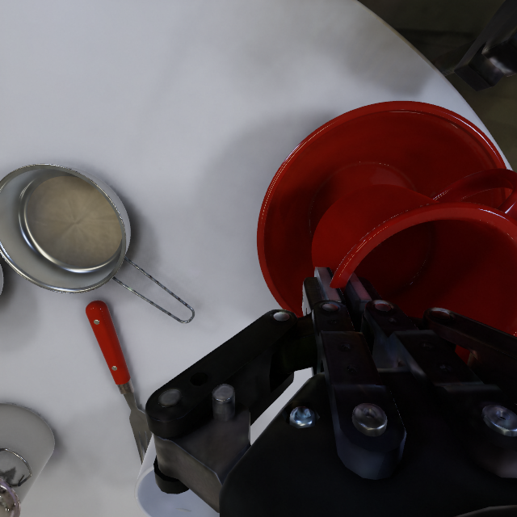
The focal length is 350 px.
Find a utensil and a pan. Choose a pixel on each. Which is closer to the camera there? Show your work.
Utensil: pixel (111, 349), depth ≈ 30.9 cm
Pan: pixel (66, 214), depth ≈ 27.5 cm
Comparison: 27.5 < 30.9
Closer: pan
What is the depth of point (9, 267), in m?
0.293
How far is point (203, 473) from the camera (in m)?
0.075
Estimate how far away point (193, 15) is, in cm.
22.7
